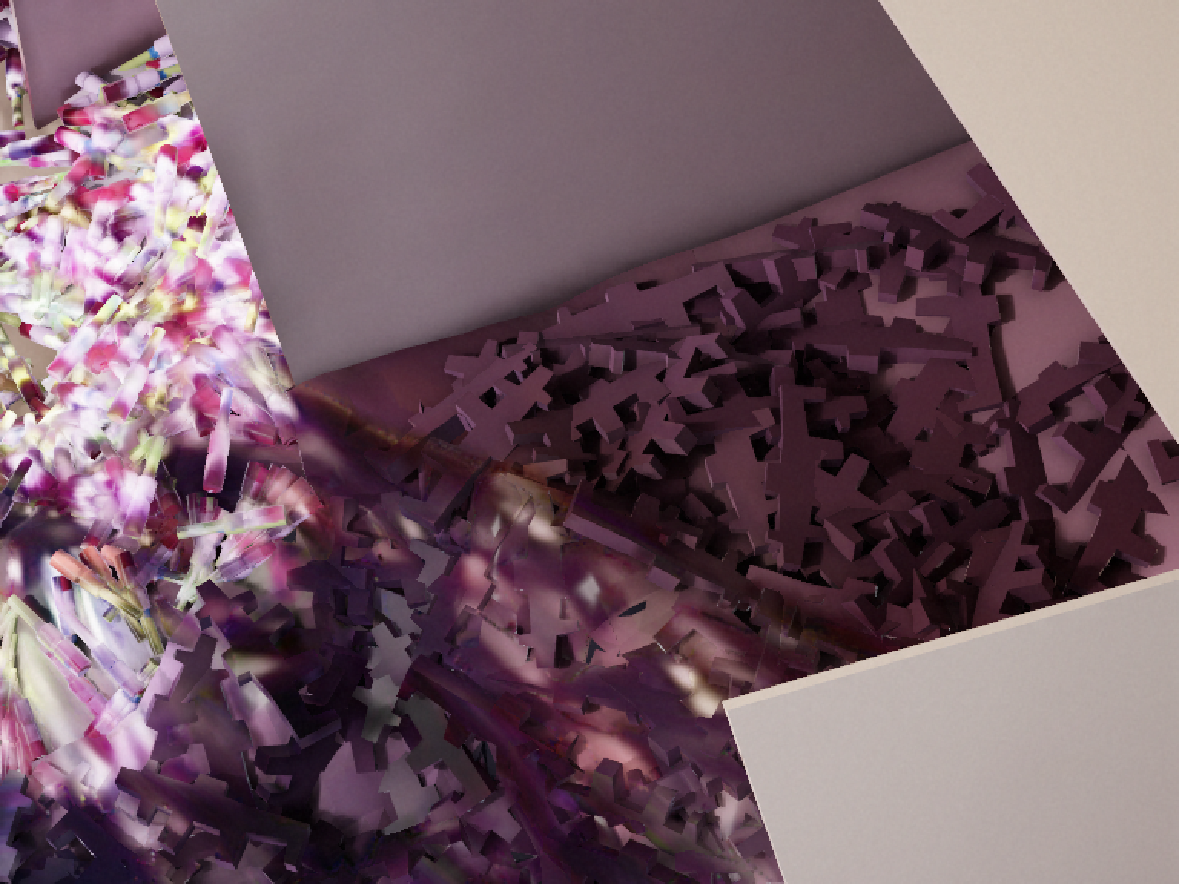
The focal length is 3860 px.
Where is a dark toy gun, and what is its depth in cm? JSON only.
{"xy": [231, 820], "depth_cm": 195.1}
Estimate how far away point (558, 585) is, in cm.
191.3
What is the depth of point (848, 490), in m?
1.93
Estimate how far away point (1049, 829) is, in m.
1.51
